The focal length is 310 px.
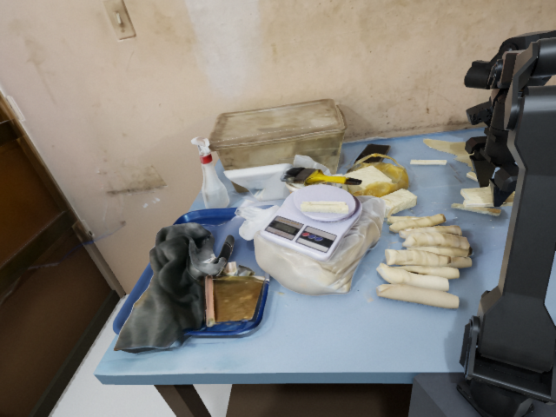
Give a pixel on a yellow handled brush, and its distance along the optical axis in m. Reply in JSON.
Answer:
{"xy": [307, 177], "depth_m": 0.796}

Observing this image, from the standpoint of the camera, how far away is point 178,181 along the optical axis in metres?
1.367

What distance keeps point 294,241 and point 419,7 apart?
0.854 meters

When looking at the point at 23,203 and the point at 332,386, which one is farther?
the point at 23,203

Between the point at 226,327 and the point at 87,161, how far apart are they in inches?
44.70

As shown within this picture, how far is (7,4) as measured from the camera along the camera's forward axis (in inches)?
40.77

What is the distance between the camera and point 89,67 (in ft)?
3.703

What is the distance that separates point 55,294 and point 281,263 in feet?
4.250

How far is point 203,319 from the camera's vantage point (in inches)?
23.01

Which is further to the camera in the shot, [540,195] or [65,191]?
[65,191]

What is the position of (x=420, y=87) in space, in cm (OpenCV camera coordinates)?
(49.1, -41.9, 107.4)

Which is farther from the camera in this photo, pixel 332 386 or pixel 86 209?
pixel 86 209

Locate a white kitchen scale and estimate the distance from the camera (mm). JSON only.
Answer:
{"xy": [288, 223], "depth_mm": 660}

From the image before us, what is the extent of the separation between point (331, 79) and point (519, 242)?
89.0 centimetres

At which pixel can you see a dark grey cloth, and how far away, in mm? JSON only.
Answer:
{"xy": [172, 261], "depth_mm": 662}

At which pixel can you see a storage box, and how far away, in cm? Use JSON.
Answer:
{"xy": [314, 115], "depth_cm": 97.7}

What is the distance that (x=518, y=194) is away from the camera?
35.0 cm

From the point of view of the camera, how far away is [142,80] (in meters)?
1.139

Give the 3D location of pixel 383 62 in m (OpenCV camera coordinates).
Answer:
(0.354, -0.488, 1.041)

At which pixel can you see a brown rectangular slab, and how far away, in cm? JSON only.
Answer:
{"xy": [227, 301], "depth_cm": 62.4}

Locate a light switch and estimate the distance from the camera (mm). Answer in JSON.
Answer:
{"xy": [115, 15], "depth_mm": 1017}

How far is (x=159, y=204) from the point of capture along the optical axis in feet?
4.754

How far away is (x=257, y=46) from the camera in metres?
1.046
